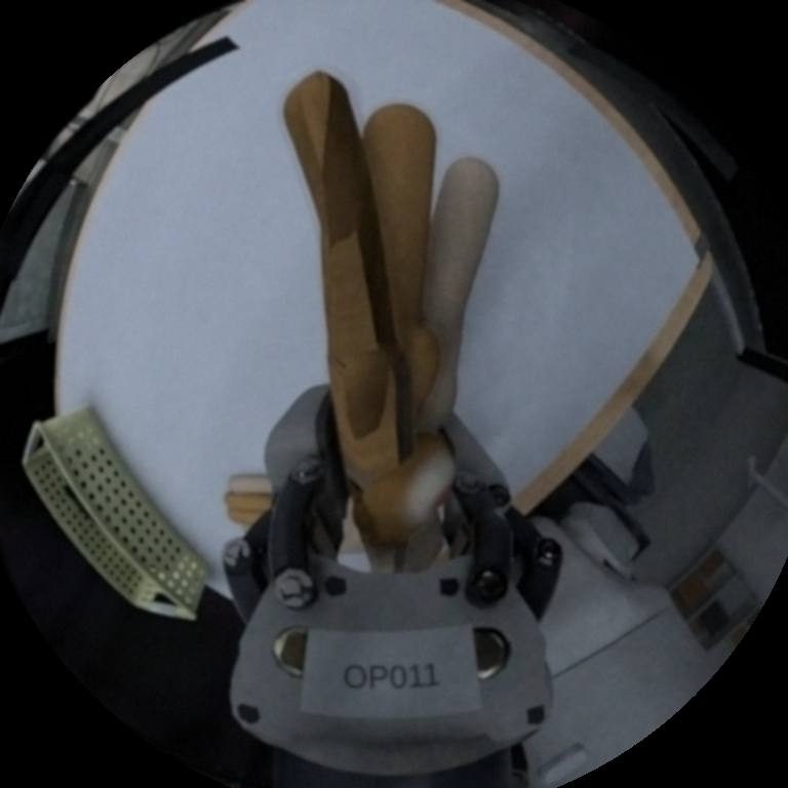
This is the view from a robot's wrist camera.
Would the green plastic basket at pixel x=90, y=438 remain out ahead of the end effector after it moves 0.4 inches forward?
Yes.
In which direction and by how much should the end effector translate sideways to align with the green plastic basket? A rough figure will do. Write numbers in words.
Left by thirteen inches.
